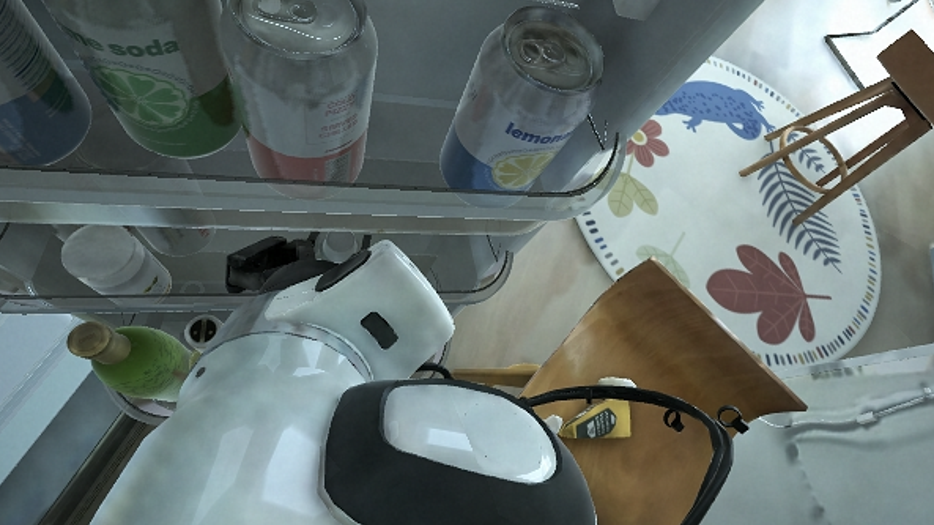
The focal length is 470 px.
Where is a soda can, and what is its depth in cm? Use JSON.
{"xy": [304, 74], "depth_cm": 19.1}
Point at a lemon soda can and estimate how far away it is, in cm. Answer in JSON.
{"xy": [525, 70], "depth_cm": 22.4}
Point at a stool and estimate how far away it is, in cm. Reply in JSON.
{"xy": [915, 67], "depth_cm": 143.4}
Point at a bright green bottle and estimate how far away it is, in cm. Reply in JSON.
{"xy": [123, 366], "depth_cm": 42.6}
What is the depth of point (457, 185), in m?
0.304
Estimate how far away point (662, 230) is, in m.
1.762
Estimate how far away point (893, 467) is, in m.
0.917
